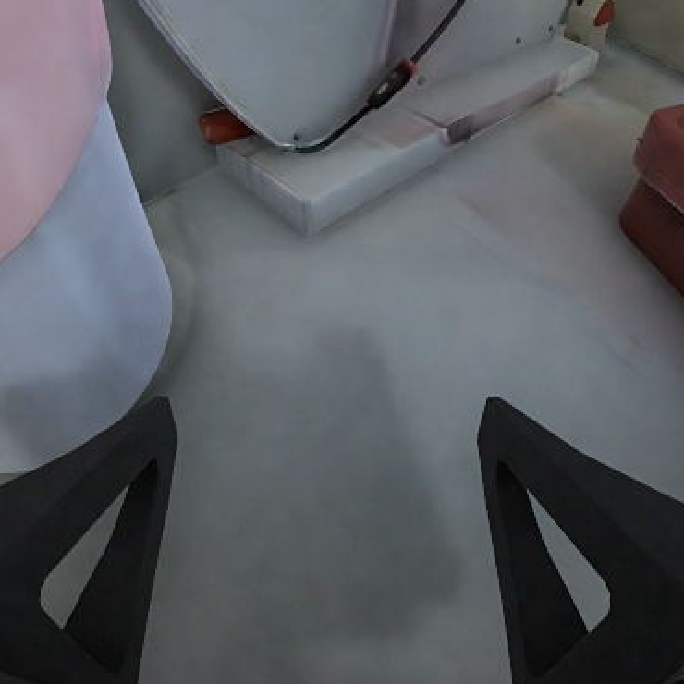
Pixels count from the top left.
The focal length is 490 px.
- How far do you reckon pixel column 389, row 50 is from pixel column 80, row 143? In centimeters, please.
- 17.6 centimeters
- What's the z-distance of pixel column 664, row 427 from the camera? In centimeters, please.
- 15.9 centimeters
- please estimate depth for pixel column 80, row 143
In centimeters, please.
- 9.1 centimeters
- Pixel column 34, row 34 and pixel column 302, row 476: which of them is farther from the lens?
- pixel column 302, row 476
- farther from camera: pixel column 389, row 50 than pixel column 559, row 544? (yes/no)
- yes
